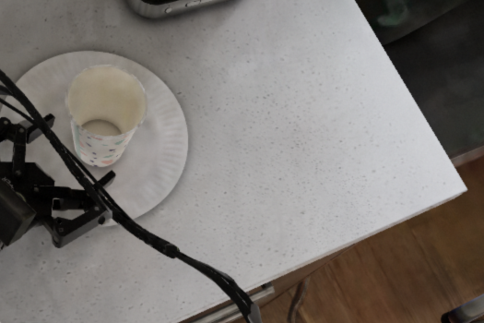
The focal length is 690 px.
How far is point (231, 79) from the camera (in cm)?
90.6
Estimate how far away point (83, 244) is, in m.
0.799
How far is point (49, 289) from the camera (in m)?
0.776
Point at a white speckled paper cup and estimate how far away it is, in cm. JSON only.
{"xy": [96, 132], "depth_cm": 83.8}
